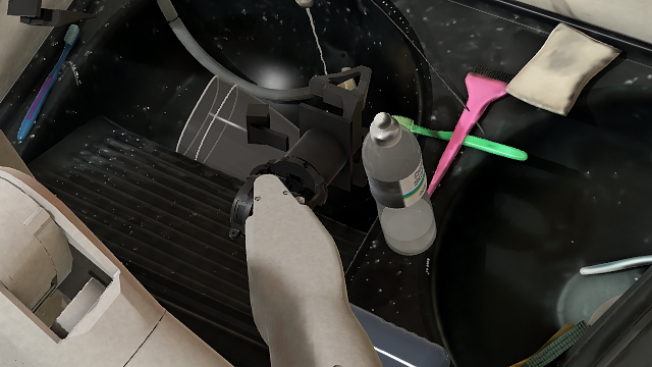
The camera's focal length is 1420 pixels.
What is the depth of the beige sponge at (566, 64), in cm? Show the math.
Physical span ~ 11.6 cm
Endpoints: (533, 105), (590, 37)
Span in the image = sqrt((590 - 533)**2 + (105 - 37)**2) = 89 px
Depth = focal length * physical span / span in the image = 1420 * 11.6 / 89 = 185.1 cm
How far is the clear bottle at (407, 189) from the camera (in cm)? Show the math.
Physical span ~ 6.1 cm
Endpoints: (373, 198), (426, 184)
Span in the image = sqrt((426 - 373)**2 + (198 - 184)**2) = 55 px
Depth = focal length * physical span / span in the image = 1420 * 6.1 / 55 = 157.5 cm
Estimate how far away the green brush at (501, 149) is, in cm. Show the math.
Physical span ~ 8.0 cm
Endpoints: (465, 139), (527, 157)
Span in the image = sqrt((527 - 465)**2 + (157 - 139)**2) = 65 px
Depth = focal length * physical span / span in the image = 1420 * 8.0 / 65 = 174.8 cm
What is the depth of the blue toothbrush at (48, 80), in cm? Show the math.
Physical span ~ 18.2 cm
Endpoints: (19, 140), (77, 25)
Span in the image = sqrt((77 - 19)**2 + (140 - 25)**2) = 129 px
Depth = focal length * physical span / span in the image = 1420 * 18.2 / 129 = 200.3 cm
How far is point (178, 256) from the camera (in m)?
1.777
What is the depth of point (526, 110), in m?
1.771
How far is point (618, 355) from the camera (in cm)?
174.7
